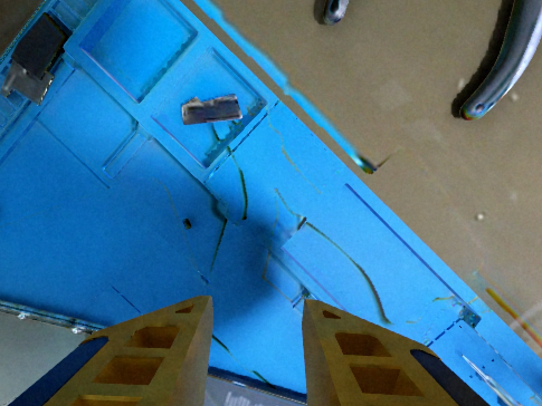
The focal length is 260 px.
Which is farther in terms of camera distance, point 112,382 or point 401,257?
point 401,257

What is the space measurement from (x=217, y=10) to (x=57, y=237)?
0.133 meters

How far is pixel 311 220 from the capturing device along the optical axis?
0.406 ft

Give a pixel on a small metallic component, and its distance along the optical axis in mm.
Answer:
(230, 107), 112 mm

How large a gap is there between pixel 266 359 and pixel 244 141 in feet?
0.360

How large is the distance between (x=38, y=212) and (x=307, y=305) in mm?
135

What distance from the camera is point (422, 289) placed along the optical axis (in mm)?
131

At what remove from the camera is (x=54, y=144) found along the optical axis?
115 millimetres

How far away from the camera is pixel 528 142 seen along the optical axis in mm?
126

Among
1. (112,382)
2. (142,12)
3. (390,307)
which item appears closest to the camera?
(112,382)

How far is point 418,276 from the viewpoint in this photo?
0.130 meters

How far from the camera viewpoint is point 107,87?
0.105 meters

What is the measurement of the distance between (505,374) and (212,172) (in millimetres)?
171

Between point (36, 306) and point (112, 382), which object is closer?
point (112, 382)

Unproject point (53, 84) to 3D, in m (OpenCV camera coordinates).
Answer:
(-0.100, -0.054, 0.109)

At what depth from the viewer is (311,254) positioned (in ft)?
0.414

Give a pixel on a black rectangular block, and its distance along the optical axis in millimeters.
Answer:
[37,77], 106 millimeters

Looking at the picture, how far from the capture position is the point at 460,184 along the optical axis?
0.417ft

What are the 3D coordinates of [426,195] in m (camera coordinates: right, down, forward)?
(0.071, -0.004, 0.127)
